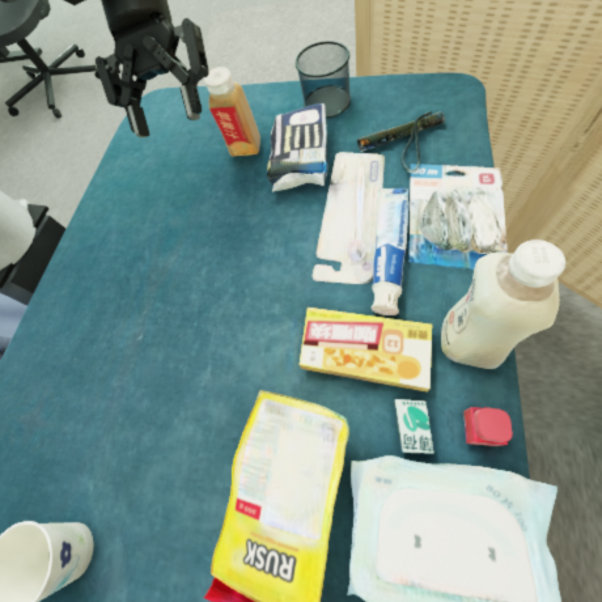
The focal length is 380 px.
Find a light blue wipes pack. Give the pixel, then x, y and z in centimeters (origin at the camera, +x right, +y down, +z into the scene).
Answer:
(467, 524), at (13.8, 18.3, 38.4)

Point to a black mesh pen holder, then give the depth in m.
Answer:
(331, 79), 0.570 m

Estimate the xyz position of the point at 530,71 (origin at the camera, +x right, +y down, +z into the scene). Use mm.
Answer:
(440, -456, 721)

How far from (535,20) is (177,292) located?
76.7cm

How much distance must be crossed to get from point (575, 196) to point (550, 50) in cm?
40.0

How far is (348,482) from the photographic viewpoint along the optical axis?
461 mm

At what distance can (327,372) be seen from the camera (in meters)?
0.492

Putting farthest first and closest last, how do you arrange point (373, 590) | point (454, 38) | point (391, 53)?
point (391, 53) > point (454, 38) > point (373, 590)

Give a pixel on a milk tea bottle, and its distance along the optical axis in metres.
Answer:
[500,301], 0.322 metres

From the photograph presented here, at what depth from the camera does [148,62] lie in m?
0.389

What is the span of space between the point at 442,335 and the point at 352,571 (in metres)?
0.250

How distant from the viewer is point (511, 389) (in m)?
0.472

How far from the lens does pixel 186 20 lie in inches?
14.38

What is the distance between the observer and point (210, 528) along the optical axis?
461mm

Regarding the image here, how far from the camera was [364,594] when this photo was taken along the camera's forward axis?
0.381m

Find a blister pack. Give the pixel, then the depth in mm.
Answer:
(467, 202), 556 mm

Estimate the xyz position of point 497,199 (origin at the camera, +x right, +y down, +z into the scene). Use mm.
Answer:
(272, -152, 552)

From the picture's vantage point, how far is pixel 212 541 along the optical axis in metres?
0.457

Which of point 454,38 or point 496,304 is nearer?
point 496,304

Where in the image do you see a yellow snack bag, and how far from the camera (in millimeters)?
(271,484), 396 millimeters

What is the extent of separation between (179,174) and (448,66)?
60.9cm

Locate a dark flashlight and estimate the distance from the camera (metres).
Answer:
(412,126), 0.595 metres

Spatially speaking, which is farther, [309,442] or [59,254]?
[59,254]
